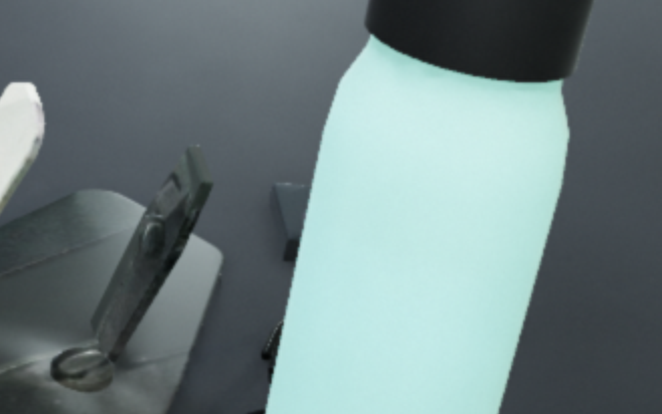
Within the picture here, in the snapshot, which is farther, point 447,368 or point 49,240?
point 49,240

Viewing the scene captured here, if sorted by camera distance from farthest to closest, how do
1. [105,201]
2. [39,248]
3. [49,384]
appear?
[105,201], [39,248], [49,384]

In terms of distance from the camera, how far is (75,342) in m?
0.575

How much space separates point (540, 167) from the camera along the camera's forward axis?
33.4 centimetres

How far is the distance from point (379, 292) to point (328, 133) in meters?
0.040

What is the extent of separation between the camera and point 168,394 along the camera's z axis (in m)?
0.554

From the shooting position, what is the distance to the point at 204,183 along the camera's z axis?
1.578 ft

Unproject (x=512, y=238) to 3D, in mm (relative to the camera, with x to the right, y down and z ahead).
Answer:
(42, 7, 338)

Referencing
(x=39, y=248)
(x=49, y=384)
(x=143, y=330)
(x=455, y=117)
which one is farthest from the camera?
(x=39, y=248)

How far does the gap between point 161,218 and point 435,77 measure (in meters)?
0.208

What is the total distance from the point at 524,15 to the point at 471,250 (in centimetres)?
5.7

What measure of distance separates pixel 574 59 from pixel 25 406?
0.894 ft

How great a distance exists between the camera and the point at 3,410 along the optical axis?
51.6 centimetres

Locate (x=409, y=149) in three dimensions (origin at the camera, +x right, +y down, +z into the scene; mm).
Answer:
(18, -13, 327)

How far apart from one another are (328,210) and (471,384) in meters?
0.056

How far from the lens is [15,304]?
593 millimetres

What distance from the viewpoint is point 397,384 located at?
13.73 inches

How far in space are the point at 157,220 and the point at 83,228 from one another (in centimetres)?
16.6

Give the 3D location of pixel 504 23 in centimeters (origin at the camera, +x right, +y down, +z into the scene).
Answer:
(3.8, -4.0, 31.5)

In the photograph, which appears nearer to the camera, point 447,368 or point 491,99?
point 491,99

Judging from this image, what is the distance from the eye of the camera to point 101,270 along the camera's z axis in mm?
634

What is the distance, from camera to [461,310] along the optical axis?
1.121 feet

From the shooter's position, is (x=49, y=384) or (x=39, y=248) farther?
(x=39, y=248)
